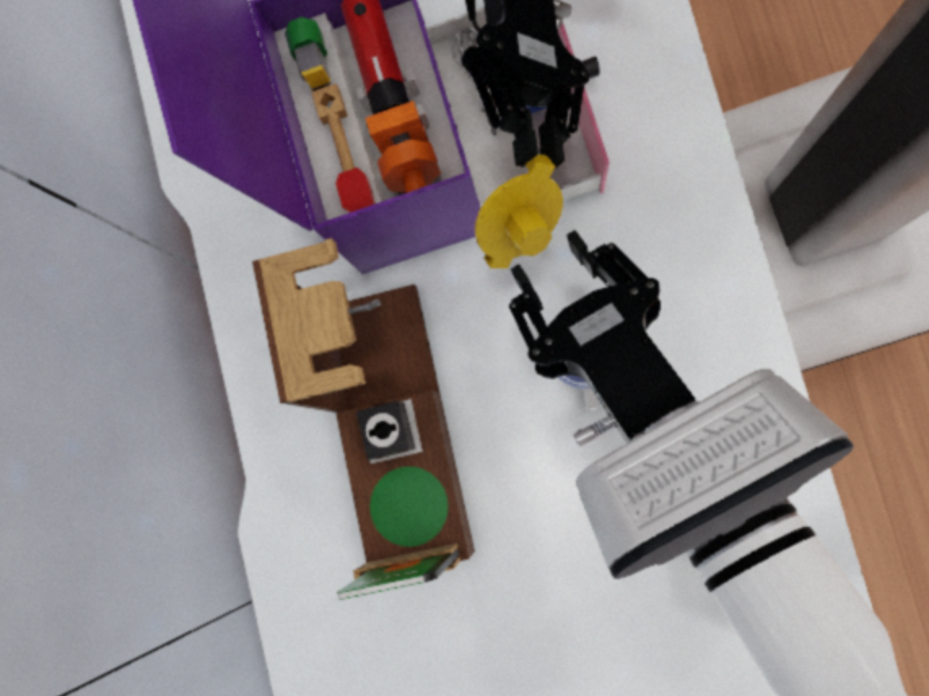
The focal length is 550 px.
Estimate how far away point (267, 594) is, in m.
0.58
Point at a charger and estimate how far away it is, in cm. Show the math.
Location: (384, 420)
Edges: (379, 405), (392, 455)
Size in the image = √((392 - 379)² + (455 - 405)²) = 52 px
Actual size ≈ 4.8 cm
Depth = focal length × actual size / size in the image = 550 × 4.8 / 52 = 50.8 cm
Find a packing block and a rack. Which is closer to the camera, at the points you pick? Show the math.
Packing block: at (407, 114), depth ≈ 46.9 cm
Rack: at (405, 514), depth ≈ 52.7 cm
Depths: 46.9 < 52.7
Answer: packing block
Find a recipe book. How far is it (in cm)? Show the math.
Location: (392, 576)
Edges: (338, 591), (450, 564)
Size in the image = √((450 - 338)² + (591 - 564)²) = 115 px
Actual size ≈ 9.0 cm
Depth = focal length × actual size / size in the image = 550 × 9.0 / 115 = 43.0 cm
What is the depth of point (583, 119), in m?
0.54
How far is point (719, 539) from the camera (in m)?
0.26
